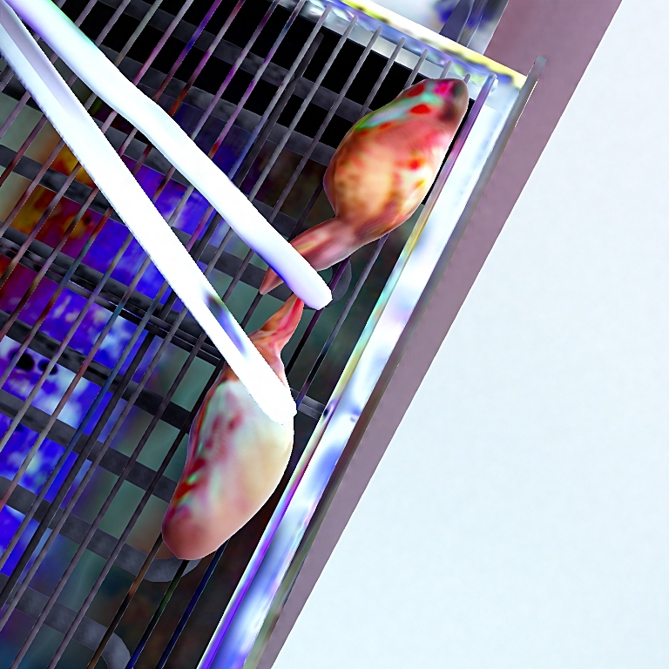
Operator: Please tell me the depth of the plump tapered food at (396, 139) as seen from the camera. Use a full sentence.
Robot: The camera sees the plump tapered food at (396, 139) at a depth of 392 millimeters.
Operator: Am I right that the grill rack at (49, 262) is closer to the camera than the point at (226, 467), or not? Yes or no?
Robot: No
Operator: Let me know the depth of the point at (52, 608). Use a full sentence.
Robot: Looking through the camera, the point at (52, 608) is about 379 millimeters away.
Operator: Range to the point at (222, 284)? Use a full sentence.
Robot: Looking through the camera, the point at (222, 284) is about 587 millimeters away.
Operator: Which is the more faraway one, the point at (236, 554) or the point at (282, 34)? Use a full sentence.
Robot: Of the point at (236, 554) and the point at (282, 34), the one with the larger depth is the point at (236, 554).
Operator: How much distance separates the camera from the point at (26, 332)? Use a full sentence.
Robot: The point at (26, 332) appears at a camera distance of 413 millimeters.
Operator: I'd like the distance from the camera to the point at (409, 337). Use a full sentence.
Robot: The z-distance from the camera to the point at (409, 337) is 394 millimeters.
